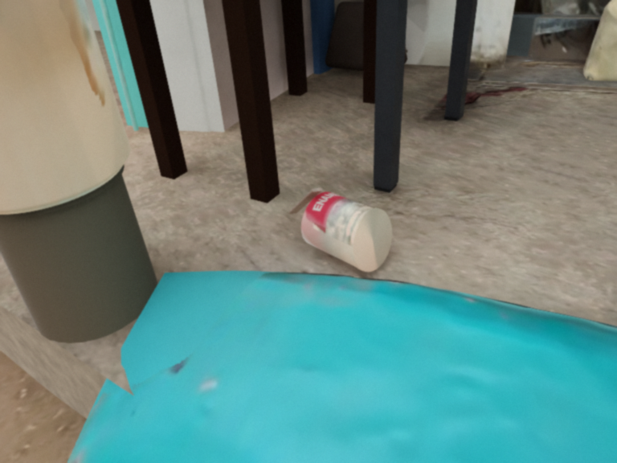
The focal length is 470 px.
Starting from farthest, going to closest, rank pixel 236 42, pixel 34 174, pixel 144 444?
pixel 236 42 → pixel 144 444 → pixel 34 174

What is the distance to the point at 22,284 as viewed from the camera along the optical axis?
0.711 metres

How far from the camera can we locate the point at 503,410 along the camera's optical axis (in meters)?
0.556

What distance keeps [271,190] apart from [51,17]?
59.0 cm

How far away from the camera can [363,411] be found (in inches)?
22.61

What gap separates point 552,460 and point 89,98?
69.1 centimetres

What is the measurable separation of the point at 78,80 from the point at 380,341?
0.512m

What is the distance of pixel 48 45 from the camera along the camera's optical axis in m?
0.544

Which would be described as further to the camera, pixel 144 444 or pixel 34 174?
pixel 144 444

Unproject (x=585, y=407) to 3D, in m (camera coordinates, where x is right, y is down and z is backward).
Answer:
(0.321, 0.204, -0.549)

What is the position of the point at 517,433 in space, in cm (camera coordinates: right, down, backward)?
(23.6, 22.8, -53.4)

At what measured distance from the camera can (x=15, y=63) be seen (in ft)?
1.723

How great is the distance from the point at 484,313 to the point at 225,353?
37.8cm

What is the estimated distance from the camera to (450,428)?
1.792 feet

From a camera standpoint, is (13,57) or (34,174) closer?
(13,57)

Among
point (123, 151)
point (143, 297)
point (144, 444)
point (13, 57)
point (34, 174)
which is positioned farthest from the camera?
point (143, 297)

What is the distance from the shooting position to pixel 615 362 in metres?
0.599

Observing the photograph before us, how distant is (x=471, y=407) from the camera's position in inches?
22.07

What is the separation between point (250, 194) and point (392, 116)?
0.360 meters

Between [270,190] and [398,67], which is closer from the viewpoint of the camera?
[398,67]

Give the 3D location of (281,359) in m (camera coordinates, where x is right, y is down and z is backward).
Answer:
(-0.036, 0.174, -0.642)

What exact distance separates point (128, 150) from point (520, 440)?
64.3cm

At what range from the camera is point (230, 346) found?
26.80 inches
